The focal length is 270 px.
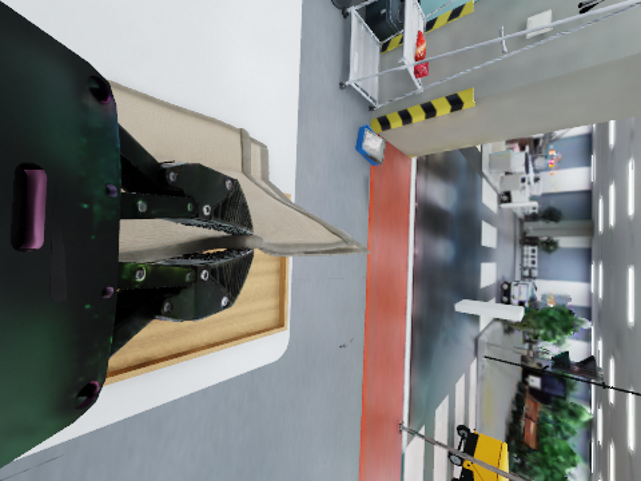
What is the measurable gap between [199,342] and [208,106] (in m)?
0.362

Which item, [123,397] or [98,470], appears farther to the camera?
[98,470]

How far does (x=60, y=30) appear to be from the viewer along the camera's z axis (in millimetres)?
332

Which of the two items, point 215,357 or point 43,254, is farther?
point 215,357

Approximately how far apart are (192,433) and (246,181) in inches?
50.25

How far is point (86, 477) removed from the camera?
988 millimetres

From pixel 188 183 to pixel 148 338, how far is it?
0.350 m

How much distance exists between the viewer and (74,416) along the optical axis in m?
0.065

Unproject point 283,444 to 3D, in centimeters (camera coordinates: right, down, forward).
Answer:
(-20.5, 115.3, 159.4)

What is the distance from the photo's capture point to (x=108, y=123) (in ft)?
0.232

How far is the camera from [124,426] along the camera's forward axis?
41.79 inches

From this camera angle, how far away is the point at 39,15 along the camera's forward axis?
1.052 feet

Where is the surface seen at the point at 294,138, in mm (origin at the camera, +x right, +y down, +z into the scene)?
(-53, -212, 576)

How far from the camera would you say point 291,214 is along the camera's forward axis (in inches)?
13.55

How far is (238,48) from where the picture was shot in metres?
0.483

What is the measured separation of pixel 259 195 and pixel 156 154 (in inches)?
5.40

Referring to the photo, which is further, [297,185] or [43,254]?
[297,185]
